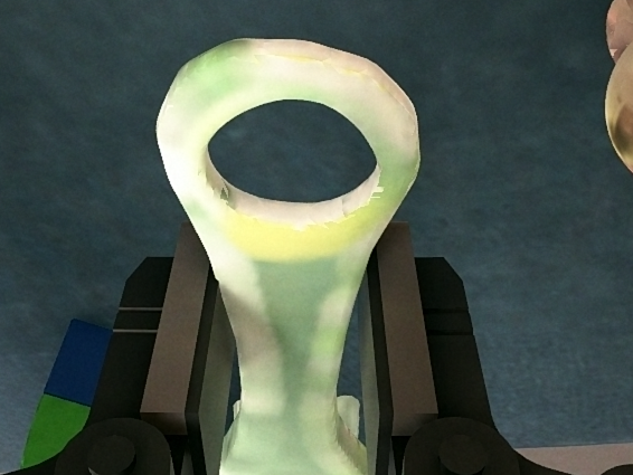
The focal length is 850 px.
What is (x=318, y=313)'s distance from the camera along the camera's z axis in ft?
0.383

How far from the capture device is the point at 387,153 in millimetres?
94

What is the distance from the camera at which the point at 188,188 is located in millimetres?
98

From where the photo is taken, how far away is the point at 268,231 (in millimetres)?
104

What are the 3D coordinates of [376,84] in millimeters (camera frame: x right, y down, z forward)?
(6, -16, 87)

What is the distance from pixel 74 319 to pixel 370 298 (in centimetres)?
26.9

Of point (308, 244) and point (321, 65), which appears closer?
point (321, 65)

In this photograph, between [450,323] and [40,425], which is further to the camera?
[40,425]

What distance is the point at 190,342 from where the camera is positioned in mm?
104

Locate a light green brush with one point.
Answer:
(311, 290)

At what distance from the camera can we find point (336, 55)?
0.284ft

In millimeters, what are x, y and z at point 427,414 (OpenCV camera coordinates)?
(13, 20, 96)

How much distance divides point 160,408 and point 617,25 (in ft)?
0.448

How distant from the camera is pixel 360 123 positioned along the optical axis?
0.091 m

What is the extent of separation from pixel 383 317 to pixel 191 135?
0.111ft

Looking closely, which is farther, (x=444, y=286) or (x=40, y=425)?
(x=40, y=425)

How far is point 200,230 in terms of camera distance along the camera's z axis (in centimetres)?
10.4

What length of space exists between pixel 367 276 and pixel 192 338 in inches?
0.97
